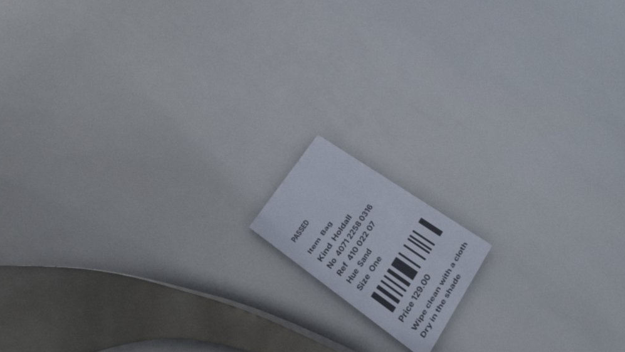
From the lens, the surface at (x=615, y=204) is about 13 cm away.
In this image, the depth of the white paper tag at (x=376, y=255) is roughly 13 cm.
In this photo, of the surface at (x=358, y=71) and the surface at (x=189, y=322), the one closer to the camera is the surface at (x=189, y=322).
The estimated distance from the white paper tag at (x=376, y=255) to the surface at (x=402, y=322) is 3 cm.
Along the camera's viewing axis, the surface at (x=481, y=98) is 15 cm out.
